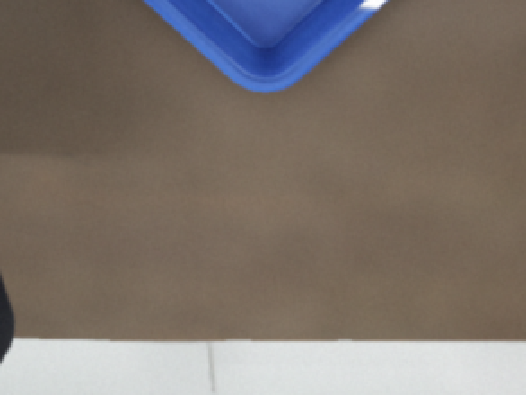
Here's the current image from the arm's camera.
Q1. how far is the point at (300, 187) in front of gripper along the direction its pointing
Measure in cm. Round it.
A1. 32cm ahead.

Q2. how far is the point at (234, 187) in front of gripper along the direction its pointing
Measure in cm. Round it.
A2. 32cm ahead.

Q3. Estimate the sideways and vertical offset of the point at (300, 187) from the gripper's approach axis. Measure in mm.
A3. It's 17mm right and 196mm down in the gripper's frame.

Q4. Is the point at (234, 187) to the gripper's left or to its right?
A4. Pretty sure it's left.

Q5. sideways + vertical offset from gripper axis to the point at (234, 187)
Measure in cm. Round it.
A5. Move the gripper 4cm left and 20cm down.

